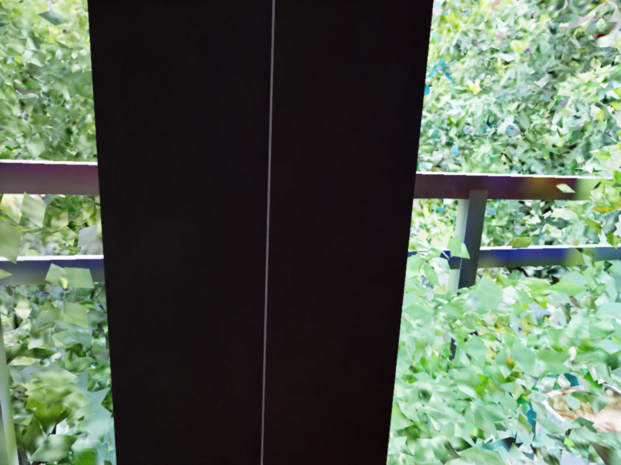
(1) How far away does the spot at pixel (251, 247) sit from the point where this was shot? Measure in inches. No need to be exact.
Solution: 6 in
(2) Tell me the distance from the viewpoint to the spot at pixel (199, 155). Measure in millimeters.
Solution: 136 mm
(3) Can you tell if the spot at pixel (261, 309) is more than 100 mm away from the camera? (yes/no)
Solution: yes
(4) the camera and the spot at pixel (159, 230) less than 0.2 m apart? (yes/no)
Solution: yes
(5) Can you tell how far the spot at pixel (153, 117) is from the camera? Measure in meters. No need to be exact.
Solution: 0.13 m
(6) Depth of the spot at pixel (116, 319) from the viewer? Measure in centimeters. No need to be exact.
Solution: 14 cm
